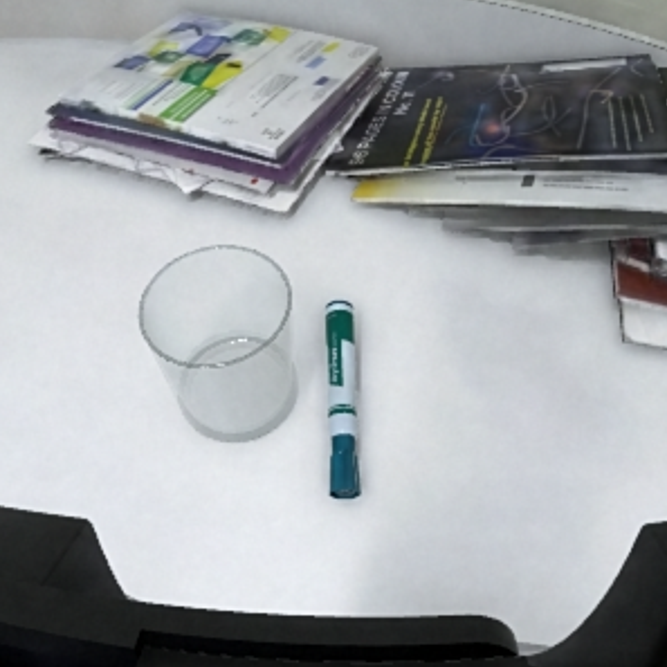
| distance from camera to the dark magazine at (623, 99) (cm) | 42.6 |
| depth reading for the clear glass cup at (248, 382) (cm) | 29.4 |
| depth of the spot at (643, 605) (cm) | 4.9 |
